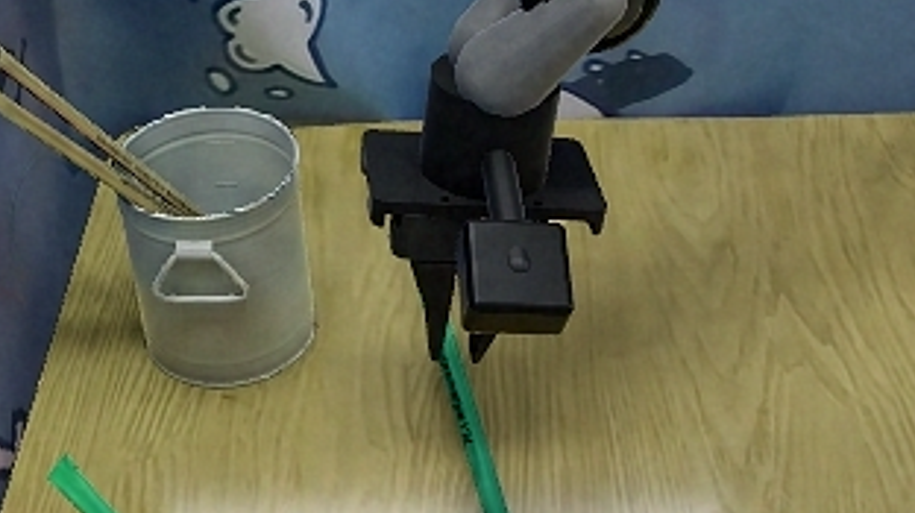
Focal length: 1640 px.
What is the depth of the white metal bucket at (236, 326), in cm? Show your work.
Actual span ~ 15.0 cm
Edge pixels: (200, 108), (230, 389)
Span in the image = sqrt((230 - 200)**2 + (389 - 108)**2) = 283 px
Depth = focal length * actual span / span in the image = 1640 * 15.0 / 283 = 86.9 cm
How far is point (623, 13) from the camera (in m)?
0.649
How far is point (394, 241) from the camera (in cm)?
70.5
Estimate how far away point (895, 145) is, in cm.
99.7
